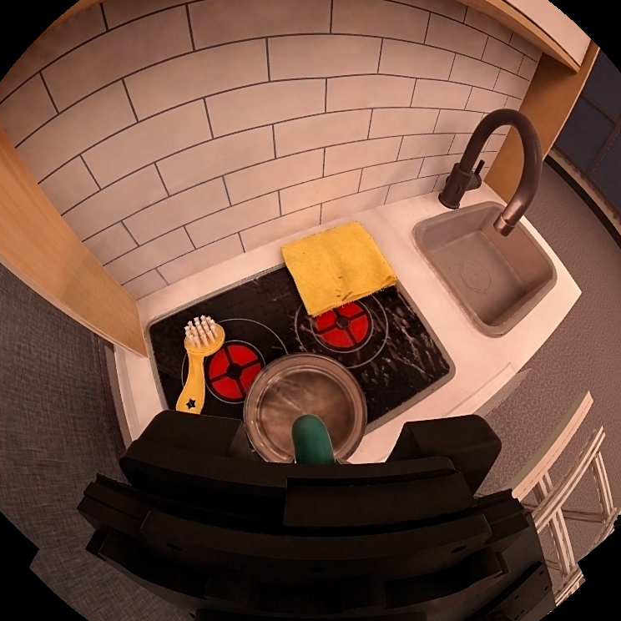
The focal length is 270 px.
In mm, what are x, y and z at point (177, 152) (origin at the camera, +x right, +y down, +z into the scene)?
(-103, -121, 161)

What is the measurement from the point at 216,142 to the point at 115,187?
0.292 feet

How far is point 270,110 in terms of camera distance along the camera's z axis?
0.17m

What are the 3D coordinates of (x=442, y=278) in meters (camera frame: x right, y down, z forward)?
(0.154, -0.037, 0.283)

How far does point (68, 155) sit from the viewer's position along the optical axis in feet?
0.36

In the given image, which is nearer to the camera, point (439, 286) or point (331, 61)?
point (331, 61)

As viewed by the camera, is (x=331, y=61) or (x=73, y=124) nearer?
(x=73, y=124)

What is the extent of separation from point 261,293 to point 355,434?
0.17 metres

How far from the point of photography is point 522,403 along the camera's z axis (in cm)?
80.1

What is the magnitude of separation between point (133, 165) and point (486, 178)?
53.6cm

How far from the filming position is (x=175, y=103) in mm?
127

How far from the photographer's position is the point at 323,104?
0.585 feet

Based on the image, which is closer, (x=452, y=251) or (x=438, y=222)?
(x=438, y=222)

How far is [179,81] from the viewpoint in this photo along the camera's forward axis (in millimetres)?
114

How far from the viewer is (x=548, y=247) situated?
325 mm

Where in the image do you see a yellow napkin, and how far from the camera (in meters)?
[344, 272], 0.275 meters

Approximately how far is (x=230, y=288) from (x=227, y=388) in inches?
4.17

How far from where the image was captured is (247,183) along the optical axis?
221 mm

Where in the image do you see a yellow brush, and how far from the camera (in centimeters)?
(198,343), 21.9 centimeters
